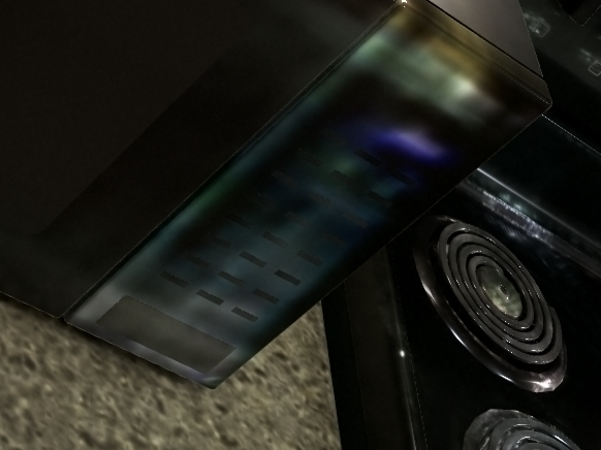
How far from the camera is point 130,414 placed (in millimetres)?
1147

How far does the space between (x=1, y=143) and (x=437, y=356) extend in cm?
48.5

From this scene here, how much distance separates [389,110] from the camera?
1.031 m

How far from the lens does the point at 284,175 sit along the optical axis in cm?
106.0

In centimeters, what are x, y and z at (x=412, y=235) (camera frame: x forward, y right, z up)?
(147.4, 9.6, -0.9)

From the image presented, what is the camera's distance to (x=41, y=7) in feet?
3.113

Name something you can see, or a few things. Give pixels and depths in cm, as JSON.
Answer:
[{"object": "stove coil", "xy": [498, 306], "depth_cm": 147.7}]

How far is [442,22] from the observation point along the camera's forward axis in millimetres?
998

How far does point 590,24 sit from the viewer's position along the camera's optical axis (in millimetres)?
1497

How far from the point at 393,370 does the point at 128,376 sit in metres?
0.234

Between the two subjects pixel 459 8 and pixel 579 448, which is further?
pixel 579 448

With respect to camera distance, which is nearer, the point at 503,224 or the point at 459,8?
the point at 459,8

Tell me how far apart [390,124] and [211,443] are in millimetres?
285

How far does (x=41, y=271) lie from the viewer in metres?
1.097

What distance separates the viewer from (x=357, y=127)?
1.038 metres

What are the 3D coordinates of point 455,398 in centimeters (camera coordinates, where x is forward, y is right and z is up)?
(135.5, 12.3, -13.8)

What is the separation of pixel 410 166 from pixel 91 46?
219mm
